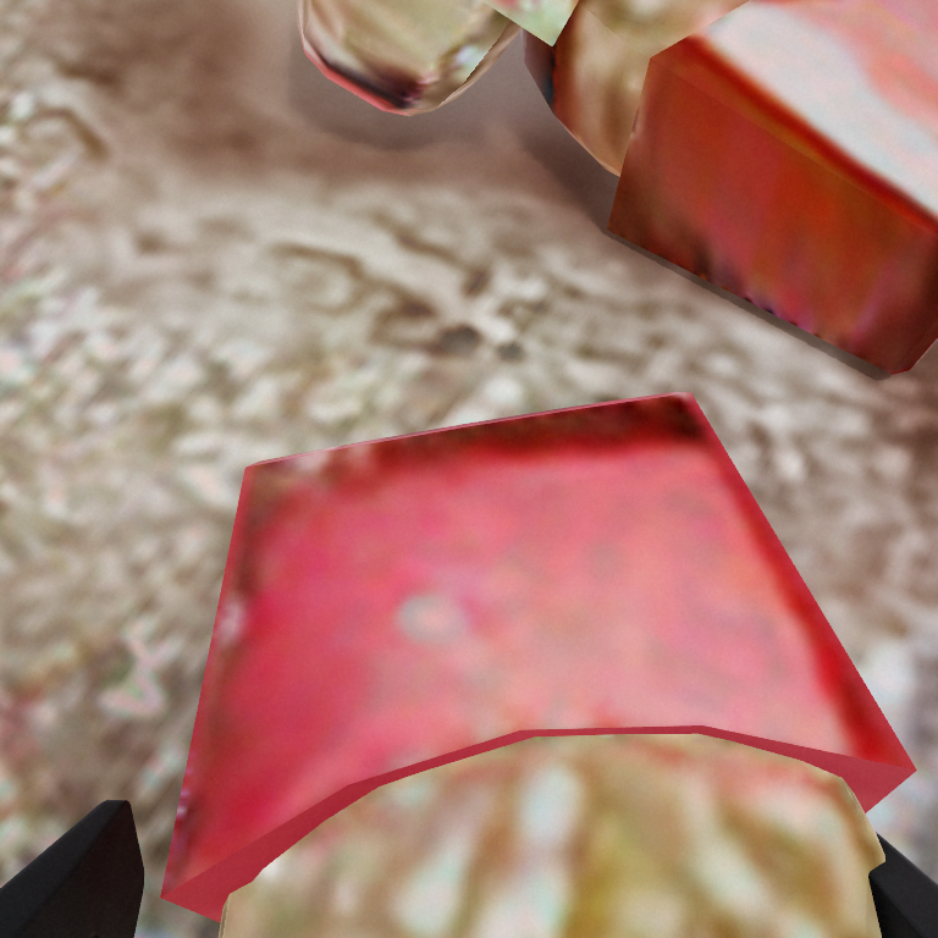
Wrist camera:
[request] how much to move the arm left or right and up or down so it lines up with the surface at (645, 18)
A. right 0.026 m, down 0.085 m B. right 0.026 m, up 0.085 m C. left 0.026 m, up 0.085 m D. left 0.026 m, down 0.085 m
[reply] B
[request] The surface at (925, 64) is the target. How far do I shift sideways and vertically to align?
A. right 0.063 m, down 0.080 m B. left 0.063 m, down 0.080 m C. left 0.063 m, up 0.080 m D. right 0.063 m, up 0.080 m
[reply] D
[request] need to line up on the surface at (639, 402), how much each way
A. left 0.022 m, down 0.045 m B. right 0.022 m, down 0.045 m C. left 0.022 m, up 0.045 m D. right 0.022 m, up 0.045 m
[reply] D
